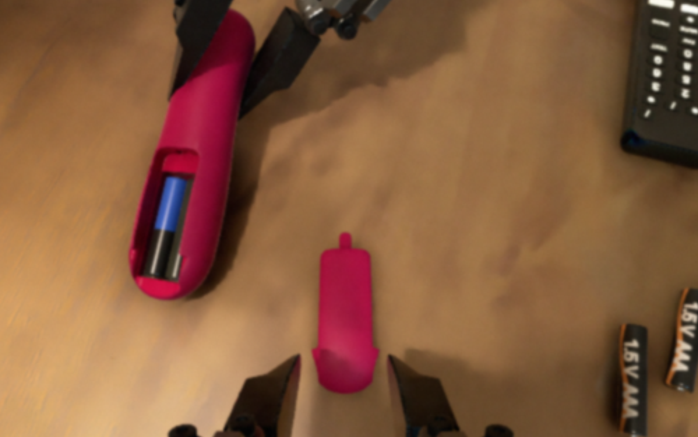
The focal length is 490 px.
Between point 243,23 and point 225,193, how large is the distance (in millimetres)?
77

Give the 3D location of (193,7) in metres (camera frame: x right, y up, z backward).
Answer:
(-0.059, 0.079, -0.184)

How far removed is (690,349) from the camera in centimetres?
19.9

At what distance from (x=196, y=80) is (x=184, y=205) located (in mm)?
54

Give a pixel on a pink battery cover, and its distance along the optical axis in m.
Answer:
(346, 337), 0.203 m

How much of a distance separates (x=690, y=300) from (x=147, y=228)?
0.770 ft

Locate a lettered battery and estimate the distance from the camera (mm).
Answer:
(635, 339), 201 mm

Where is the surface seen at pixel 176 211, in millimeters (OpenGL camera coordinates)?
(-75, 3, -212)

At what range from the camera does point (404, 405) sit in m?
0.130

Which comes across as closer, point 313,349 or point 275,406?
point 275,406

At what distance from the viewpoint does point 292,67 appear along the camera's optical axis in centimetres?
21.4

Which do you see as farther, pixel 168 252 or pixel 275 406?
pixel 168 252

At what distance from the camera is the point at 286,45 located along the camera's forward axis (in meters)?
0.205

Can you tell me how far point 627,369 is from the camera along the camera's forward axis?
19.8cm

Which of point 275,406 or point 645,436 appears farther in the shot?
point 645,436

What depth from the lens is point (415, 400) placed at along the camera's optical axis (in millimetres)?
134

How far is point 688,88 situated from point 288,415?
239 millimetres

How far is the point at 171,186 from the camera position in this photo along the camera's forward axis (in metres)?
0.212

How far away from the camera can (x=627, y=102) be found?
242 mm
